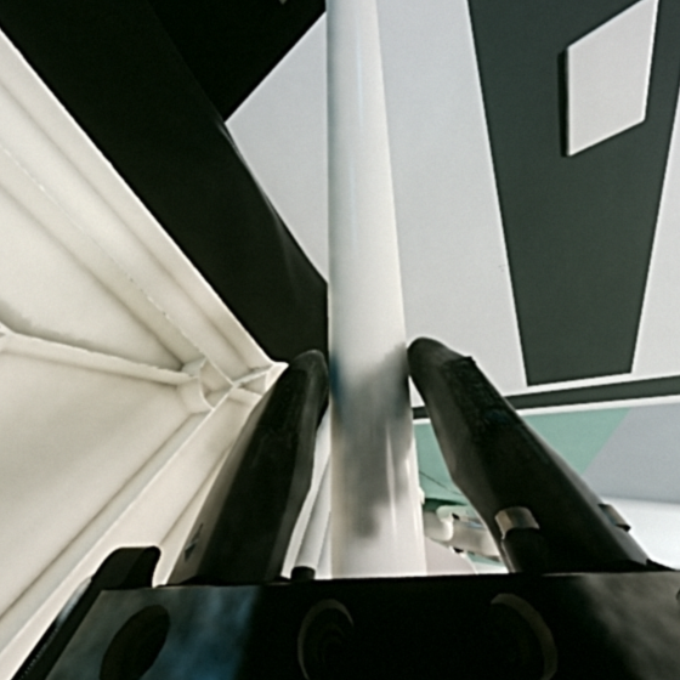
The distance from the camera to the surface at (145, 551) is 3.3 centimetres.
Along the camera's viewing axis, the surface at (557, 290) is 47.5 centimetres out.
Of the pair the surface at (508, 143) and the surface at (562, 293), the one farther out is the surface at (562, 293).
A string stretched from the surface at (90, 479) to the surface at (561, 304) would measure 74.2 centimetres.
